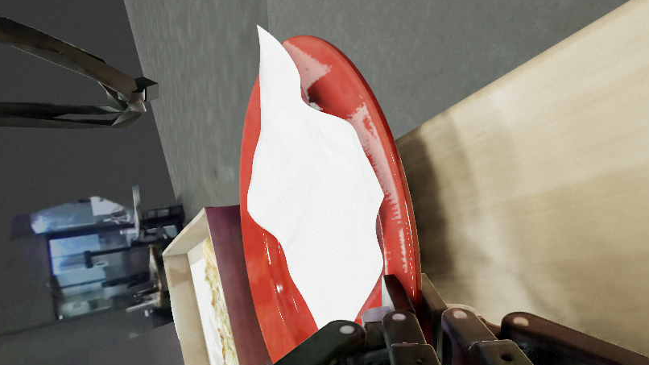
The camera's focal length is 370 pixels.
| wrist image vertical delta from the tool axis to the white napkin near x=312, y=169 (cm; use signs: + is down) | -4.4 |
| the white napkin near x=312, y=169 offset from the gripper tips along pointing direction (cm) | 10.6 |
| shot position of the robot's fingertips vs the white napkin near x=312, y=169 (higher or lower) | lower |
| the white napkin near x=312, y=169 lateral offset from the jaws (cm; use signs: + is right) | -4.4 |
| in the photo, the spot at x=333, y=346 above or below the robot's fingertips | below |
